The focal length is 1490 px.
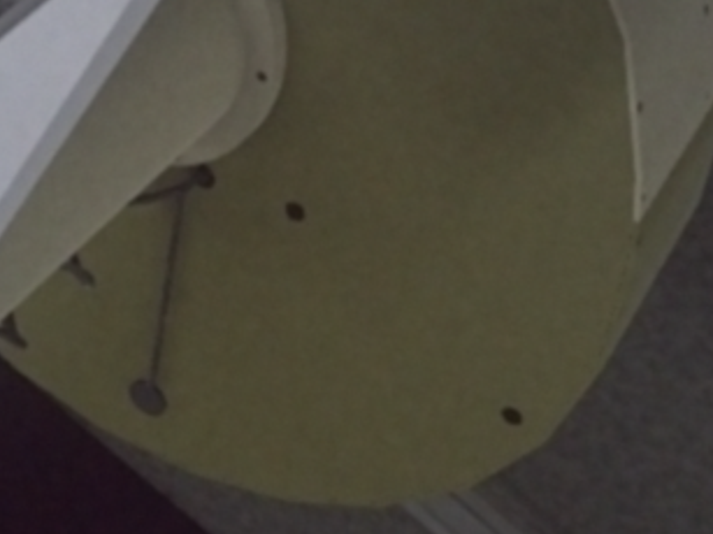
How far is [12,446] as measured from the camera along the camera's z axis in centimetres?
157.2

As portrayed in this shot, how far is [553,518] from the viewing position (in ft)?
4.451

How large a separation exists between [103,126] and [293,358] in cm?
26.7

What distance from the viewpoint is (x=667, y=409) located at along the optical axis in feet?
4.002

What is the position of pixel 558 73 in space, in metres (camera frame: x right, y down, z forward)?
(0.091, -0.088, 0.674)

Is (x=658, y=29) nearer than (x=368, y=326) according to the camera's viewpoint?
Yes

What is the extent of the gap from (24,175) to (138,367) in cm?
60.9

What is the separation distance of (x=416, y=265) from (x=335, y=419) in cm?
14.4

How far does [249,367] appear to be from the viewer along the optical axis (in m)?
0.900

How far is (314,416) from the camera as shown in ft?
2.943

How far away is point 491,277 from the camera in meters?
0.765

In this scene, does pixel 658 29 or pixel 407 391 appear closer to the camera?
pixel 658 29

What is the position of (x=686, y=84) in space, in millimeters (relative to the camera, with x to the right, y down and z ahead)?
(160, -89, 726)

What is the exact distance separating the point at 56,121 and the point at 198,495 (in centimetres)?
130.2

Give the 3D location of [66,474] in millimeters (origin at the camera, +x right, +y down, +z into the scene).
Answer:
(-309, 221, 1581)

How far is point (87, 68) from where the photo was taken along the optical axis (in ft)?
1.034

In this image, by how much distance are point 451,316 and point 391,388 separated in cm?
7.6

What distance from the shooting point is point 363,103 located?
2.424 ft

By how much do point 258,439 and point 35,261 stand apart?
1.090ft

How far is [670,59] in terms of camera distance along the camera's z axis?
69.9cm
